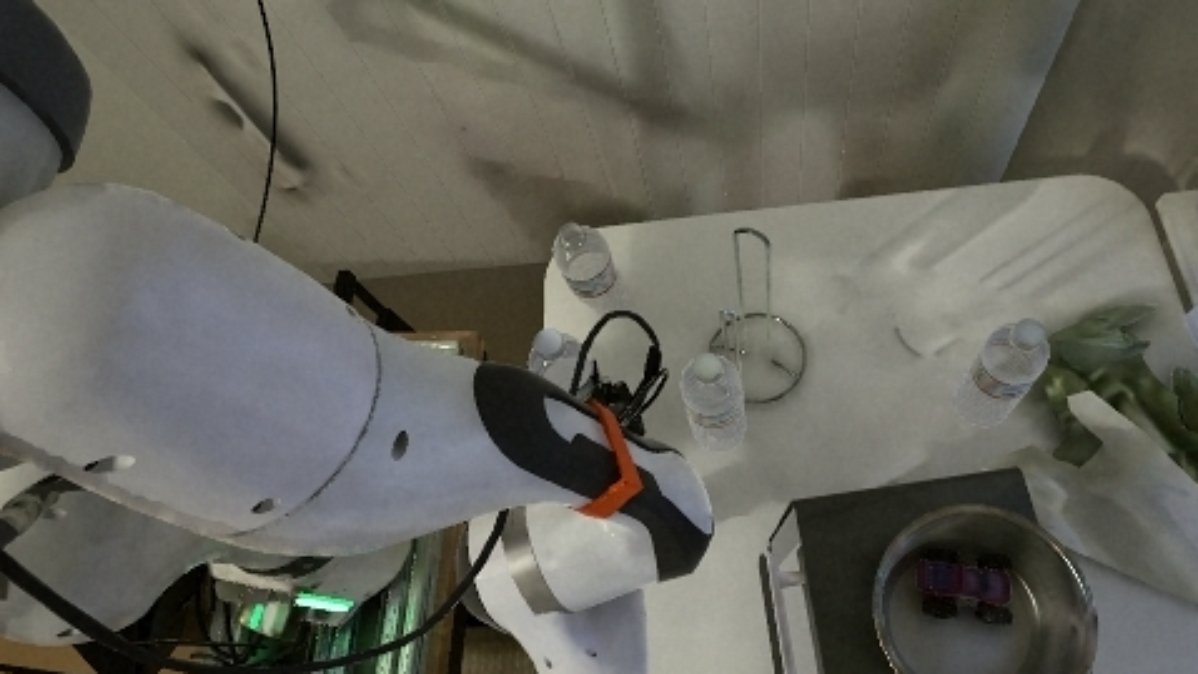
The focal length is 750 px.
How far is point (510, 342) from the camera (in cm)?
181.5
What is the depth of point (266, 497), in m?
0.276
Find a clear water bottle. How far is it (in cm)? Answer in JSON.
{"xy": [991, 397], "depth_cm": 78.9}
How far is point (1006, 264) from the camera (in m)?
0.955
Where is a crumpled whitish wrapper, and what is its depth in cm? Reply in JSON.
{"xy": [1156, 544], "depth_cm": 76.9}
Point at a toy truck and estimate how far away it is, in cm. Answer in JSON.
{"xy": [971, 587], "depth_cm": 56.3}
